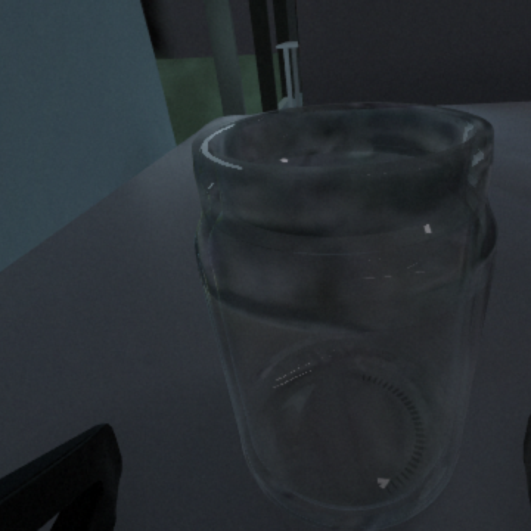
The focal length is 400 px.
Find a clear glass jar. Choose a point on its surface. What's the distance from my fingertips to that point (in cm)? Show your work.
Where the fingertips would meet: pixel (316, 444), depth: about 9.3 cm
Clear glass jar: pixel (347, 331), depth: about 7.7 cm
Forward = object depth - fingertip depth = 7.7 - 9.3 = -1.6 cm
Right of the fingertips: about 0.6 cm
Down from the fingertips: about -2.9 cm
Total distance = sqrt(forward^2 + right^2 + down^2) = sqrt((-1.6)^2 + 0.6^2 + (-2.9)^2) = 3.4 cm
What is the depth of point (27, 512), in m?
0.067
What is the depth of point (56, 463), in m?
0.075
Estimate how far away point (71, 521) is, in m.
0.083
